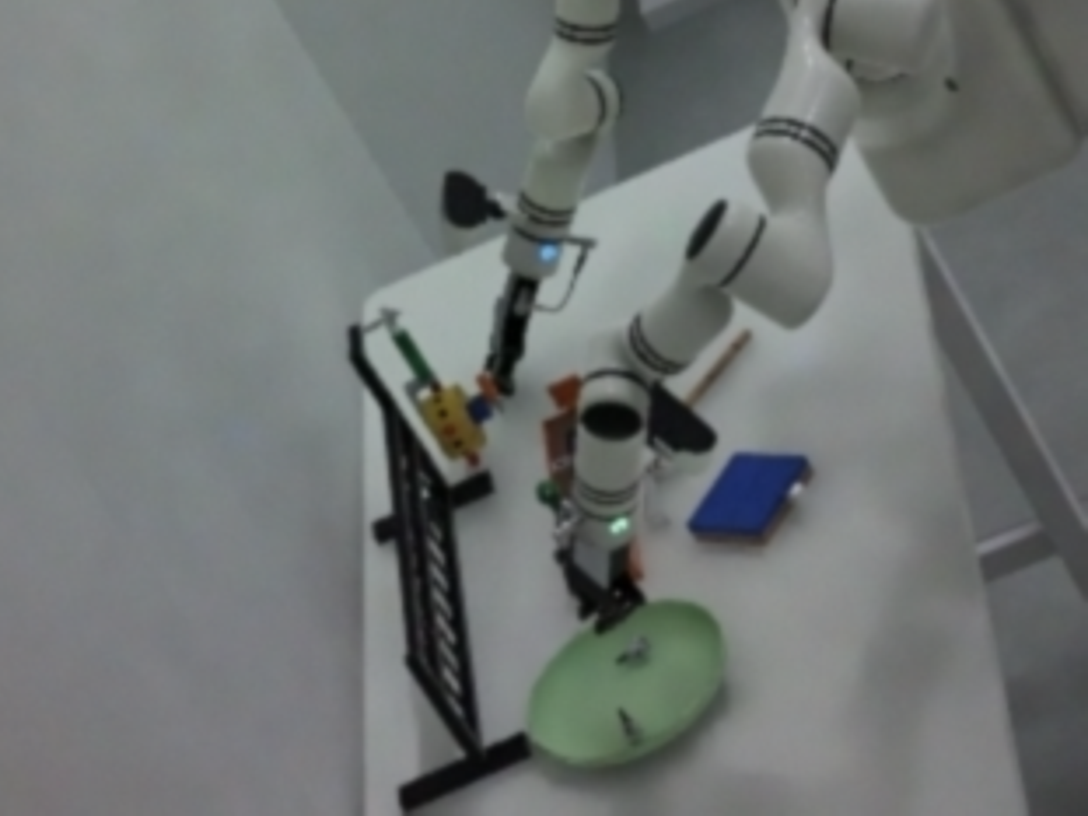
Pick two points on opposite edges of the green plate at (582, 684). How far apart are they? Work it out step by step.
True span ~ 19.2 cm
Endpoints: (532, 732), (723, 636)
Apparent span = sqrt((723 - 532)**2 + (732 - 636)**2) = 214 px
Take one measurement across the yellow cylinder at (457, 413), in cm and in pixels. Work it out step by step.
True span ~ 6.6 cm
Endpoints: (445, 389), (475, 449)
Apparent span = sqrt((475 - 445)**2 + (449 - 389)**2) = 67 px
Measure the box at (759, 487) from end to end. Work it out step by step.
True span ~ 10.0 cm
Endpoints: (723, 542), (781, 455)
Apparent span = sqrt((781 - 723)**2 + (542 - 455)**2) = 105 px
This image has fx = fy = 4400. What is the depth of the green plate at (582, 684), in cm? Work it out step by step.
Depth = focal length * true span / apparent span = 4400 * 19.2 / 214 = 394.8 cm
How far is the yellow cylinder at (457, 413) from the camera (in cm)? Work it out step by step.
Depth = focal length * true span / apparent span = 4400 * 6.6 / 67 = 433.4 cm
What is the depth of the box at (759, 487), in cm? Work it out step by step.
Depth = focal length * true span / apparent span = 4400 * 10.0 / 105 = 419.0 cm
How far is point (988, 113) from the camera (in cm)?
378.8
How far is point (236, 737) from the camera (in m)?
3.81
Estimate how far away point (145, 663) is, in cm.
367.7
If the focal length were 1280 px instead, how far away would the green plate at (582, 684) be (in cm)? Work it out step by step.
Depth = focal length * true span / apparent span = 1280 * 19.2 / 214 = 114.8 cm
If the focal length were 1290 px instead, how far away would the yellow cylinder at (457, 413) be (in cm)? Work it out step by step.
Depth = focal length * true span / apparent span = 1290 * 6.6 / 67 = 127.1 cm
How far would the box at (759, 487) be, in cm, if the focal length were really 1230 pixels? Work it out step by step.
Depth = focal length * true span / apparent span = 1230 * 10.0 / 105 = 117.1 cm
